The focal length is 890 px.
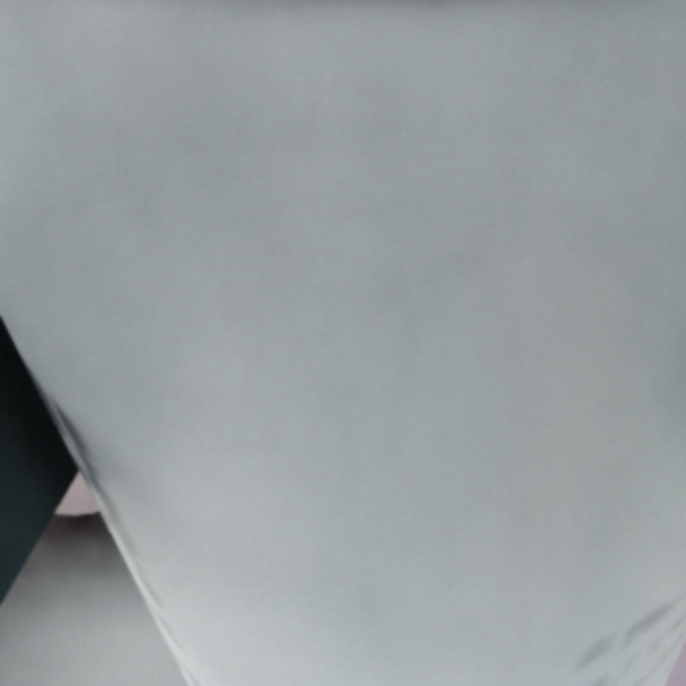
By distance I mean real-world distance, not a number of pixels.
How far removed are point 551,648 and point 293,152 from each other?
0.038 m

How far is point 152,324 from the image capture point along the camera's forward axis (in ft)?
0.113

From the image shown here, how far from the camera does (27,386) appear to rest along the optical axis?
0.063 m

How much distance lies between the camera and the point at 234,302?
0.103ft

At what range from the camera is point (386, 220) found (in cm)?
2.8

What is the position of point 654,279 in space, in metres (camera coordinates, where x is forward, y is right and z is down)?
(0.030, 0.011, -0.002)

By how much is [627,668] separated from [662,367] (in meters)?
0.036

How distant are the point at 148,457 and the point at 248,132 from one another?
2.1 cm

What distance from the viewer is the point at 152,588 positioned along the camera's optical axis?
0.062 meters

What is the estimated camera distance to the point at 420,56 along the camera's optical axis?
0.025 meters

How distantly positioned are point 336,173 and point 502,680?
0.039m

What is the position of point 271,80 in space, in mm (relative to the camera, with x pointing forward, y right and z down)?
(26, -2, -8)

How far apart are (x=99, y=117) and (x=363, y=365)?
0.012 m

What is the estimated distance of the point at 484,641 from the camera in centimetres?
5.1

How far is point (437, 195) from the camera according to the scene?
0.028 m

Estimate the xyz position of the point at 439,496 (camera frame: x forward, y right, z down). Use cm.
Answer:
(3.9, 0.4, 0.7)

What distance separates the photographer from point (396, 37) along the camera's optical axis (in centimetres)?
2.5

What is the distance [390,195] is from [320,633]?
32 mm
